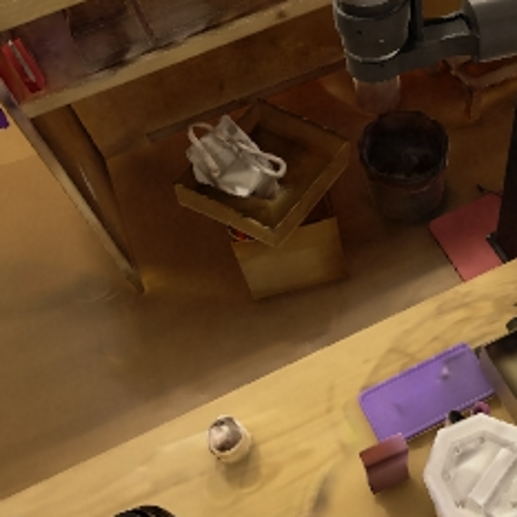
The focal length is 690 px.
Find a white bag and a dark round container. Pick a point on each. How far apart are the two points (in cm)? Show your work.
White bag: pixel (227, 158), depth: about 183.3 cm
Dark round container: pixel (398, 178), depth: about 216.8 cm
Difference across the image: about 51.3 cm
Depth difference = 216.8 - 183.3 = 33.5 cm
Distance = sqrt(difference across the image^2 + depth difference^2) = sqrt(51.3^2 + 33.5^2) = 61.3 cm
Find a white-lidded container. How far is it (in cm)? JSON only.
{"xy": [504, 480], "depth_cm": 79.3}
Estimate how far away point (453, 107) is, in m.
2.643
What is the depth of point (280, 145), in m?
2.173
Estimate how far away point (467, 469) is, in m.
0.806
